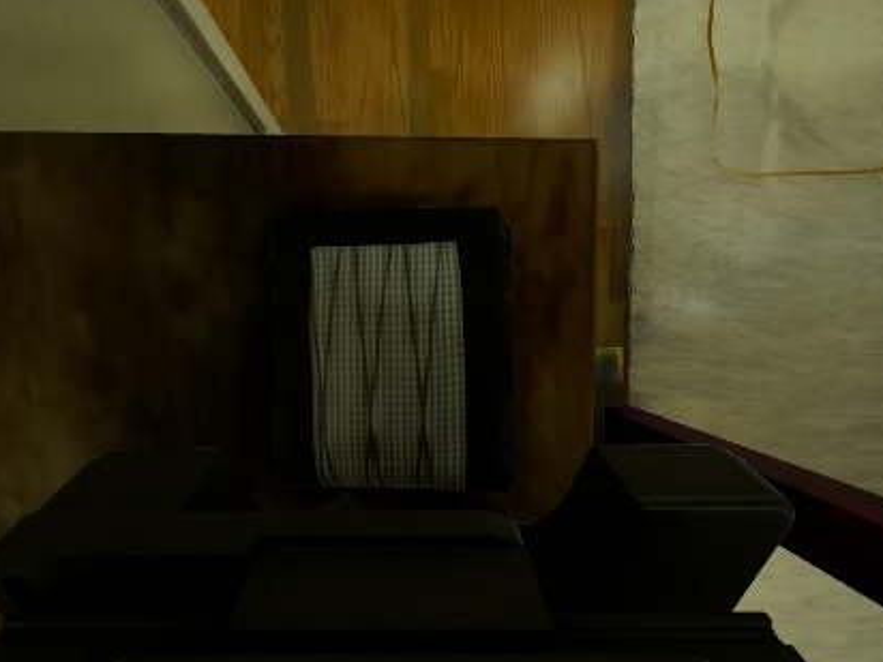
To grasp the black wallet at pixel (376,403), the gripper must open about 0.086m.
